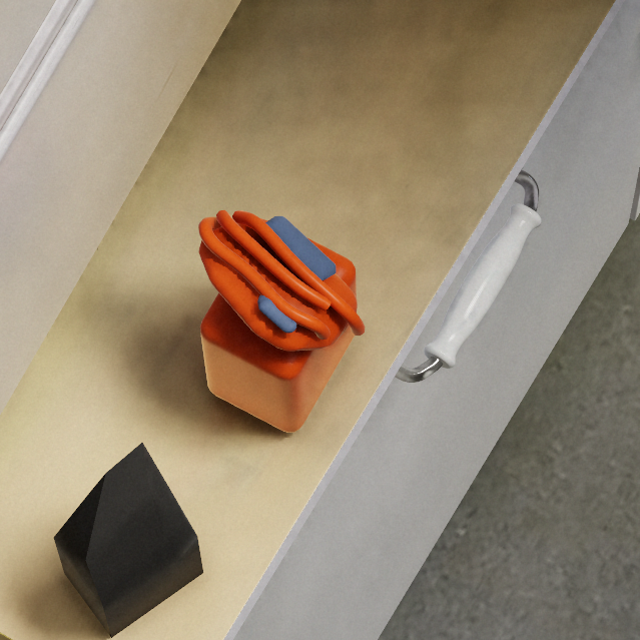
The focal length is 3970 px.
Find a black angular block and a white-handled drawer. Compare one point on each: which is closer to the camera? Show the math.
Black angular block: pixel (113, 551), depth ≈ 194.5 cm
White-handled drawer: pixel (451, 333), depth ≈ 215.4 cm
Comparison: 194.5 < 215.4
Answer: black angular block
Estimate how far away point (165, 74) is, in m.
2.001
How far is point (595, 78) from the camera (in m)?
2.366
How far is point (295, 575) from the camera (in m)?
2.305
